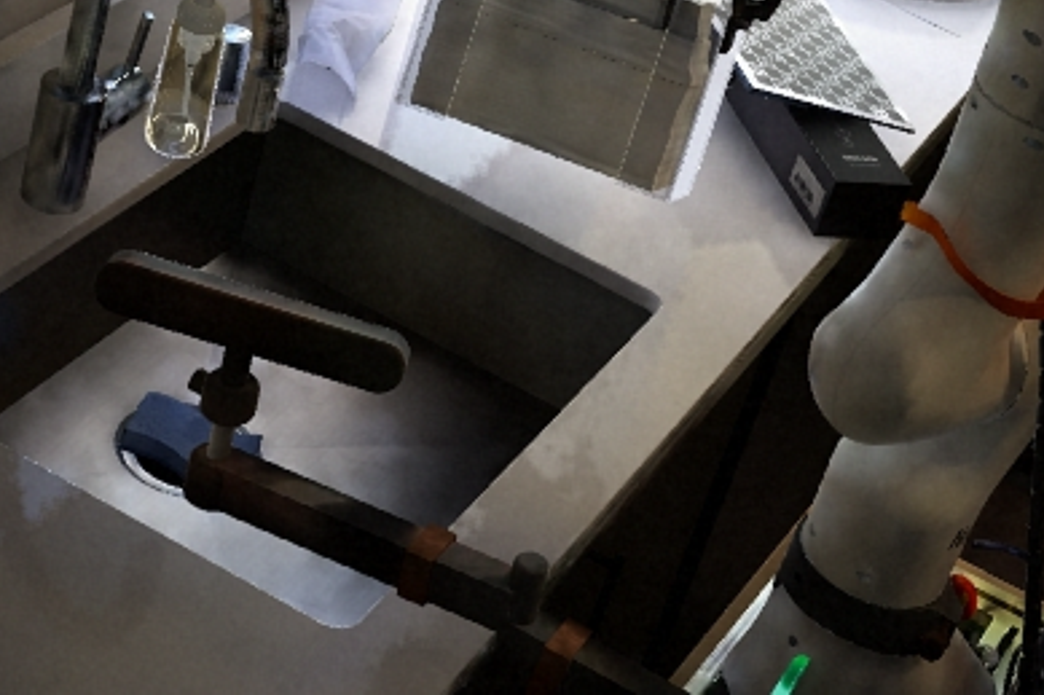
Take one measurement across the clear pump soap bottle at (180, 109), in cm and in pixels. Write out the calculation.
Physical size: about 11.1 cm
Endpoints: (170, 155), (197, 35)
Apparent size = sqrt((197 - 170)^2 + (155 - 35)^2) = 123 px
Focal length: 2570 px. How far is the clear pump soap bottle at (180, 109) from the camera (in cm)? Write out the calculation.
Depth = focal length * physical size / apparent size = 2570 * 11.1 / 123 = 231.9 cm
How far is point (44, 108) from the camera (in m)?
2.052
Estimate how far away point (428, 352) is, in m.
2.385
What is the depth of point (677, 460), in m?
2.336
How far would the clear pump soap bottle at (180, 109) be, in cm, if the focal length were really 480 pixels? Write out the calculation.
Depth = focal length * physical size / apparent size = 480 * 11.1 / 123 = 43.3 cm
